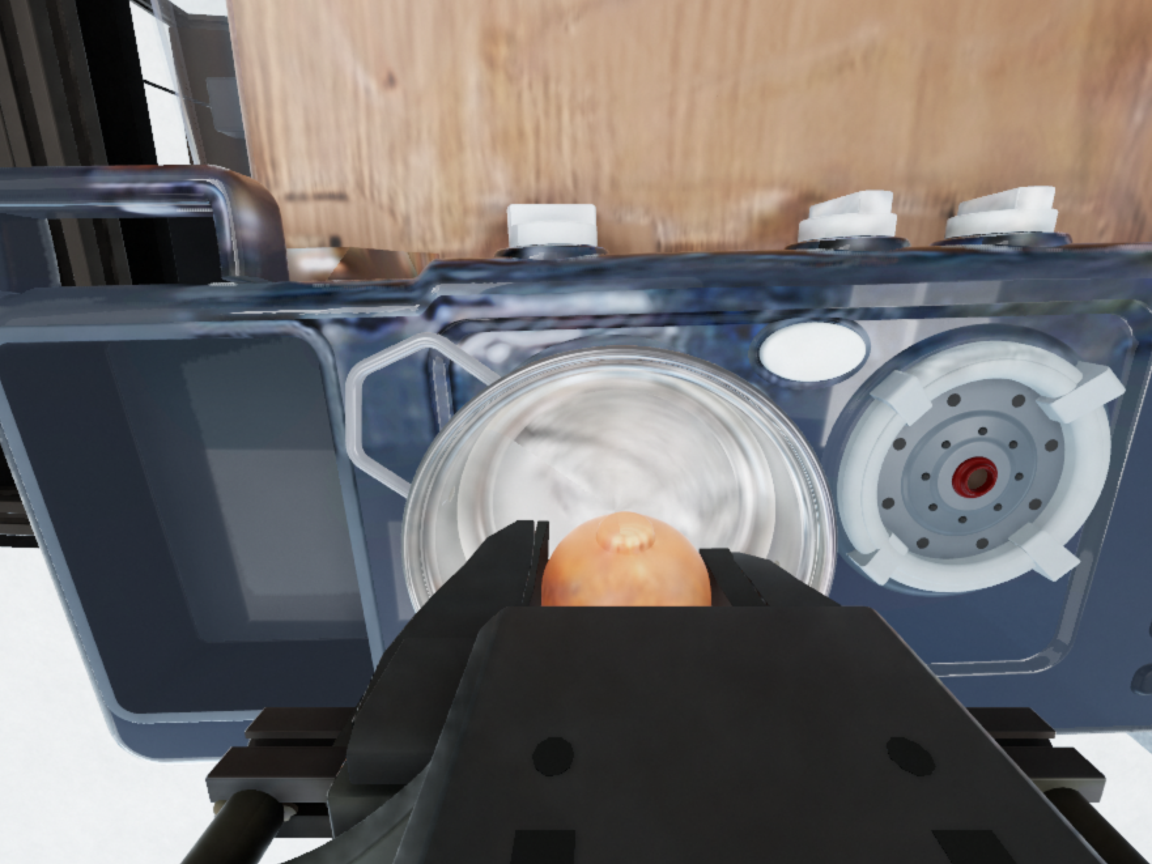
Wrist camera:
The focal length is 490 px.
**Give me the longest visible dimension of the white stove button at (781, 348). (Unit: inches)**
1.2

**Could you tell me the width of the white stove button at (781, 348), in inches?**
0.7

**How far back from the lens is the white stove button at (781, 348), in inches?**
5.5

